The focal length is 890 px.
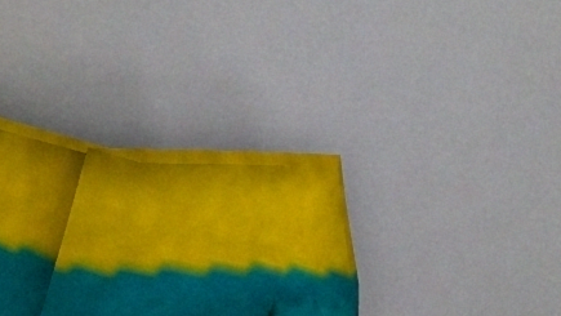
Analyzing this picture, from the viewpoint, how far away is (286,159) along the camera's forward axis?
0.363 feet

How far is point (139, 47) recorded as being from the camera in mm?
126

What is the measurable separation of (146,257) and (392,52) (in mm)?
58

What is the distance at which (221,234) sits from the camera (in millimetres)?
109

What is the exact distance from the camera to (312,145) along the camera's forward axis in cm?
13.7

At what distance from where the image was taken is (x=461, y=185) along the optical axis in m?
0.148

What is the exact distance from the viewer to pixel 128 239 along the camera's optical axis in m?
0.104

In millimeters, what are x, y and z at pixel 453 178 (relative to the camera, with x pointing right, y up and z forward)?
(29, -3, 147)

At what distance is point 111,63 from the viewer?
0.125 metres

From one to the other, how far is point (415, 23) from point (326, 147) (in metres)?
0.026

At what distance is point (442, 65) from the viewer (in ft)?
0.479

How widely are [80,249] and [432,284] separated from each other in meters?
0.065

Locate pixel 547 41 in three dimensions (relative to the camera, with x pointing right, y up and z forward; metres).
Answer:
(0.046, 0.020, 0.154)

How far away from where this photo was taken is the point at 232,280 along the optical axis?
0.362 ft

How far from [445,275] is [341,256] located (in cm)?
4.0

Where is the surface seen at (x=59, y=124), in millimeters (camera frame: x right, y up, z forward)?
(-30, 5, 122)
